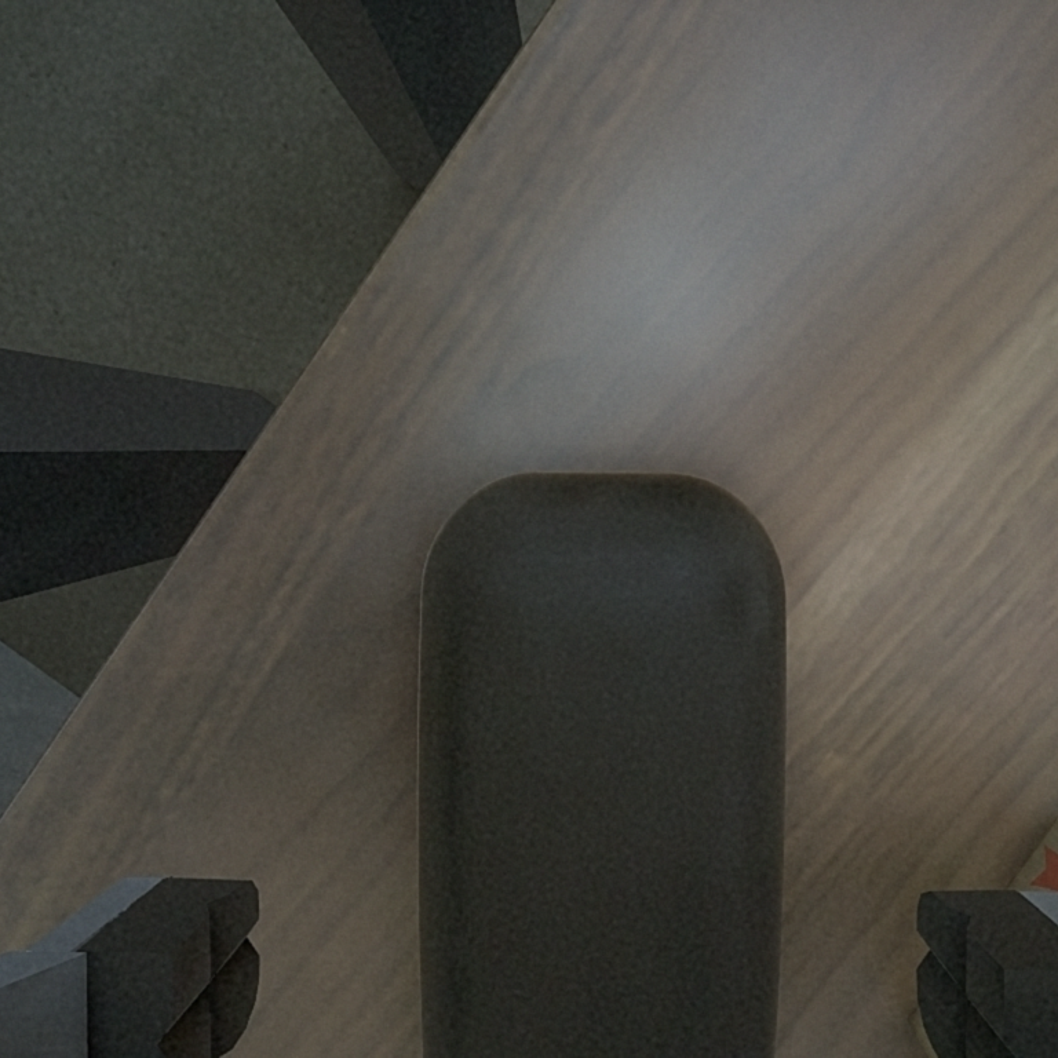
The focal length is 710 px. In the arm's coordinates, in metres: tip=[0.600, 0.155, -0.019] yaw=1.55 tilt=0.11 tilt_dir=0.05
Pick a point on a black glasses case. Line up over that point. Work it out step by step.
Black glasses case: pixel (652, 606)
Spot straight below the gripper: (584, 825)
Error right in the picture ≈ 0.010 m
Error up in the picture ≈ 0.035 m
Picture right, in the arm's axes = (cos(yaw), sin(yaw)) = (cos(1.55), sin(1.55)) = (0.021, 1.000)
Picture up, in the arm's axes = (-sin(yaw), cos(yaw)) = (-1.000, 0.021)
Move = error right · picture right + error up · picture up = 0.010 · (0.021, 1.000) + 0.035 · (-1.000, 0.021) = (-0.035, 0.011) m
New position = tip + move = (0.600, 0.155) + (-0.035, 0.011) = (0.565, 0.166) m
Length of the move = √((-0.035)² + 0.011²) = 0.037 m
Lined up already (within 0.02 m)? 0.037 ≥ 0.02, so no
